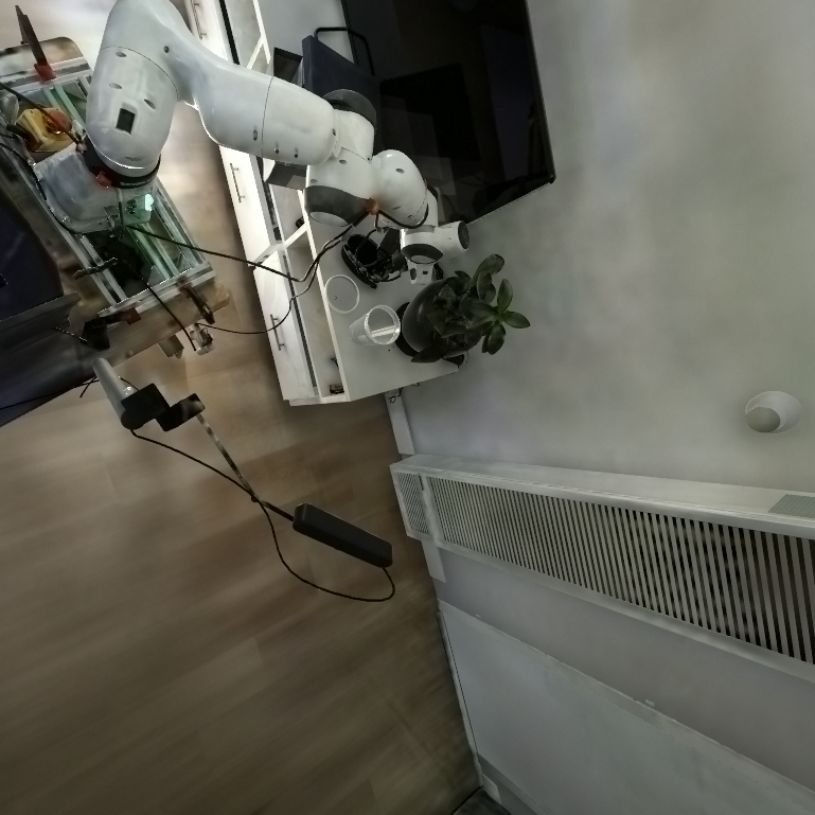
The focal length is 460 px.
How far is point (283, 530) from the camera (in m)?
1.969
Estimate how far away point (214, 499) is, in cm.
182.7
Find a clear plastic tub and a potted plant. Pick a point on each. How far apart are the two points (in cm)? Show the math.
Clear plastic tub: at (384, 321), depth ≈ 141.7 cm
Potted plant: at (460, 314), depth ≈ 137.9 cm
Difference across the image ≈ 22.7 cm
Depth difference = 141.7 - 137.9 = 3.8 cm
Distance = sqrt(difference across the image^2 + depth difference^2) = sqrt(22.7^2 + 3.8^2) = 23.0 cm
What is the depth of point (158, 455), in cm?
172.6
